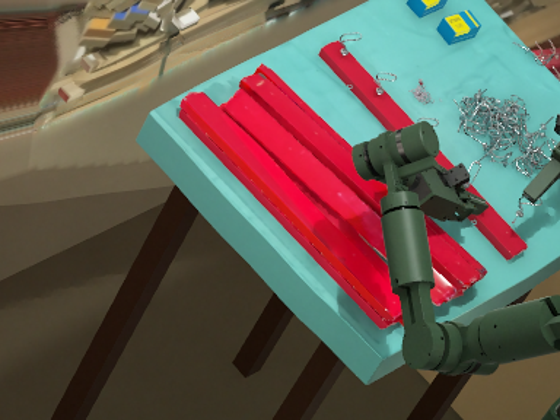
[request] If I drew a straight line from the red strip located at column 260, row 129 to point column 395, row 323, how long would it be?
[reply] Approximately 0.37 meters.
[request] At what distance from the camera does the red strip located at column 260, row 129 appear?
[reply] 4.41 meters from the camera.
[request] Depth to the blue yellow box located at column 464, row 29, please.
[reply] Estimated at 4.73 meters.
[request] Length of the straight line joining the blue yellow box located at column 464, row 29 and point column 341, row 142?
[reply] The distance is about 0.41 meters.
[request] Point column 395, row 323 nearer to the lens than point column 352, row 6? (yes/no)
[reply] Yes
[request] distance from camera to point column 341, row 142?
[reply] It's about 4.44 meters away.
